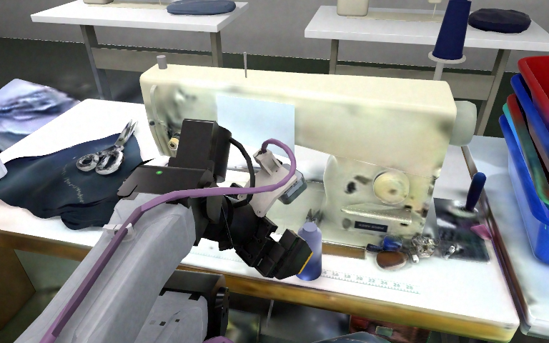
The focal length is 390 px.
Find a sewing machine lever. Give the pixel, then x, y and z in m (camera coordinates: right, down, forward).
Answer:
[399, 214], at (0.214, 0.074, 0.674)

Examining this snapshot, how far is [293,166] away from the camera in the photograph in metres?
0.400

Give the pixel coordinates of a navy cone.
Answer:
(460, 17)

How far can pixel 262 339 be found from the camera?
4.456 feet

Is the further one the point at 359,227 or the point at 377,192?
the point at 359,227

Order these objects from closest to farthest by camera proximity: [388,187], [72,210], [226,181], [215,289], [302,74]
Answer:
[215,289], [388,187], [302,74], [72,210], [226,181]

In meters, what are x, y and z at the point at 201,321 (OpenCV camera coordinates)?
(-0.075, 0.156, 0.408)

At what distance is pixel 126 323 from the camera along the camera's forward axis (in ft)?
0.831

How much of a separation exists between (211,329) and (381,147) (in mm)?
391

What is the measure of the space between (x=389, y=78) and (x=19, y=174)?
2.721ft

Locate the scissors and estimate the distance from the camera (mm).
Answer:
(116, 148), 960 mm

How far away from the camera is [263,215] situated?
1.614 ft

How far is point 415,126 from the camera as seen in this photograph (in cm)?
61.2

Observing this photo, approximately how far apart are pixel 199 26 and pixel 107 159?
1.351m

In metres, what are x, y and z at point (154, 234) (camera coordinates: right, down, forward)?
(-0.091, 0.048, 0.297)

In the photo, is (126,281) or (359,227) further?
(359,227)

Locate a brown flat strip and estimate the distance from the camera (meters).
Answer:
[349,254], 0.697 meters

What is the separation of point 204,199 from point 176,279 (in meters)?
0.137

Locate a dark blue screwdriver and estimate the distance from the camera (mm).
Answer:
(474, 199), 759 mm

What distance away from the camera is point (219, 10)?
2.187 m

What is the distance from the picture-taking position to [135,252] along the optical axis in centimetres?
28.0

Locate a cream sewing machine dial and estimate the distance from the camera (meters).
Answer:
[390,189], 0.650 meters

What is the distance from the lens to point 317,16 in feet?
7.100
